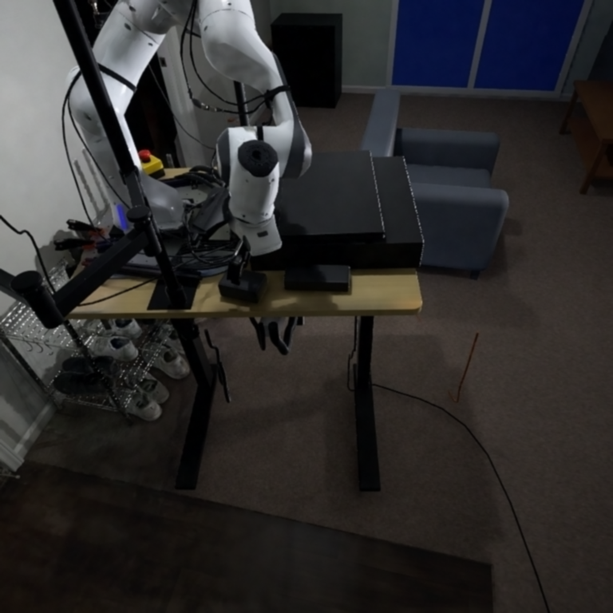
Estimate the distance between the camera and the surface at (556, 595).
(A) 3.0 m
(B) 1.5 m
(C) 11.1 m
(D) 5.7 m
(B)
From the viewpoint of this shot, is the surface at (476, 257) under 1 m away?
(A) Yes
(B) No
(B)
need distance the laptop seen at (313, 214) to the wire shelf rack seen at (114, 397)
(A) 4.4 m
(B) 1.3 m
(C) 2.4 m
(B)
